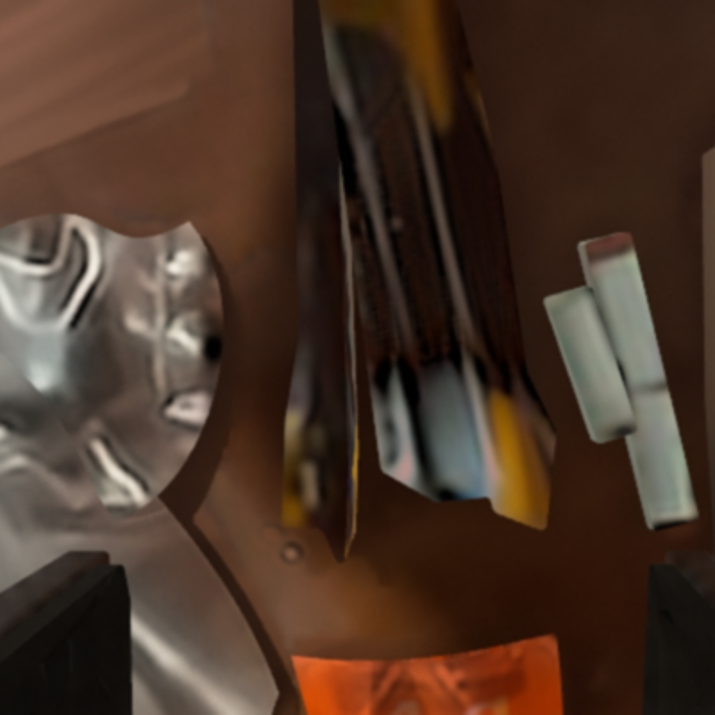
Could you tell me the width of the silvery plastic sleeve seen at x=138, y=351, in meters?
0.037 m

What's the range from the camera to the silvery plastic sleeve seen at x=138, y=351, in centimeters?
11.8 cm

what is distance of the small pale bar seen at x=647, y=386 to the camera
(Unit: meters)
0.121 m

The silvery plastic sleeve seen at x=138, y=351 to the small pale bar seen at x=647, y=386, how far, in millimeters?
93 mm

